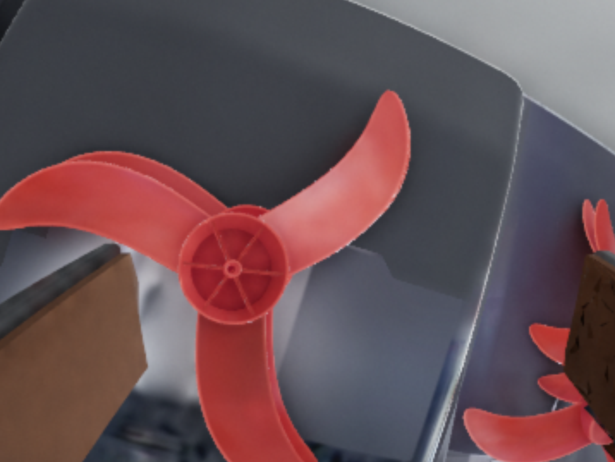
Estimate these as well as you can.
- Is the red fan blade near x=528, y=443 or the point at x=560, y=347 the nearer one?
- The red fan blade near x=528, y=443
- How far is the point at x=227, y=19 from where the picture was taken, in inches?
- 16.3 inches
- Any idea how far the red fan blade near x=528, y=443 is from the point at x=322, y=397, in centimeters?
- 25.4 centimeters
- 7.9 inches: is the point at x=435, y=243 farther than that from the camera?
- Yes
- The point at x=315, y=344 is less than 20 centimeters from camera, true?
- No
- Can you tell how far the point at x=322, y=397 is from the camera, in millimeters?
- 395 millimeters
